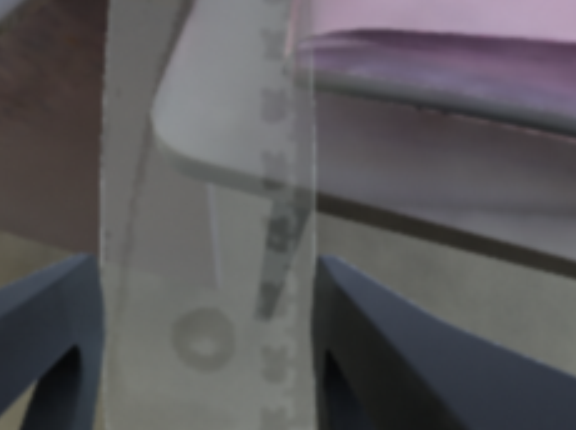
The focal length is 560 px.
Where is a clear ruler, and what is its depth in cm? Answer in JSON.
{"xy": [204, 268], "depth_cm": 8.5}
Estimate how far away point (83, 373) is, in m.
0.072
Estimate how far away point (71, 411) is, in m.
0.067
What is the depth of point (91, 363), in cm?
7.6
